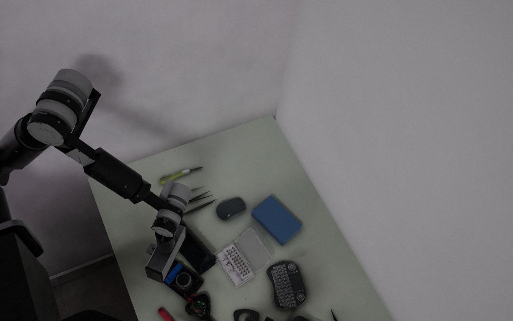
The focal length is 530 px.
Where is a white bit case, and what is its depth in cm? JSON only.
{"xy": [251, 246], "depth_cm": 157.5}
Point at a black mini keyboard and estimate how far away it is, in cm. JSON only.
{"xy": [289, 296], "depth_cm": 152.2}
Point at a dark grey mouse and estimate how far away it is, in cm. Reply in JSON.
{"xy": [232, 210], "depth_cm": 163.8}
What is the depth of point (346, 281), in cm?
157.3
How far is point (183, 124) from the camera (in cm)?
168.2
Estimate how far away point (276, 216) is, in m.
1.637
